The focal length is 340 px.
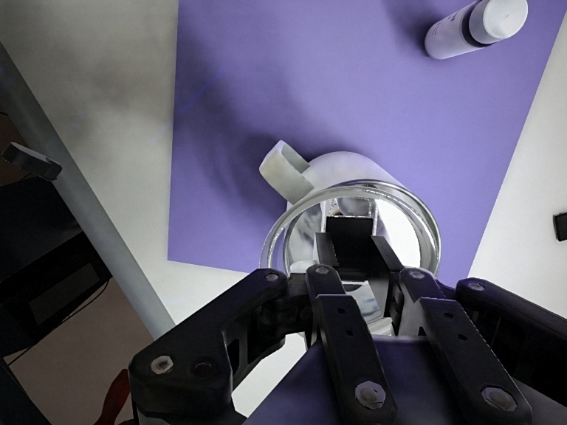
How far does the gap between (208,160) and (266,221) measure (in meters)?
0.07

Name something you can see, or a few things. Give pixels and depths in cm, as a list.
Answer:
- bottle (461,41): 18.7 cm

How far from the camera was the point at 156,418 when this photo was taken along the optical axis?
0.244 ft

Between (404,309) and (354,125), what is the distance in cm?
17.3

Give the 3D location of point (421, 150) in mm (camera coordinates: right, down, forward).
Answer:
(106, -48, 260)

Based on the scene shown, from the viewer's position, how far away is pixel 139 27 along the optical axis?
243 mm

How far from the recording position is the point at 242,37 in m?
0.24

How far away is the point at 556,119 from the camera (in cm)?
25.2

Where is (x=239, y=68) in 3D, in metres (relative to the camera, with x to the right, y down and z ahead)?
(-0.032, -0.105, 0.247)

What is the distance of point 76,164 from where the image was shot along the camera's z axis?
27.7 centimetres

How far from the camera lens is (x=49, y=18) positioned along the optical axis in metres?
0.24

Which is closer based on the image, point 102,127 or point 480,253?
point 102,127

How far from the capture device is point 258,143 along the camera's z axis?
0.26m

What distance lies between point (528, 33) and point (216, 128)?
22.9cm

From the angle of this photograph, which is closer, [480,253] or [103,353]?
[480,253]

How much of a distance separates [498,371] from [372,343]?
1.05 inches

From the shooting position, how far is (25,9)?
9.52 inches
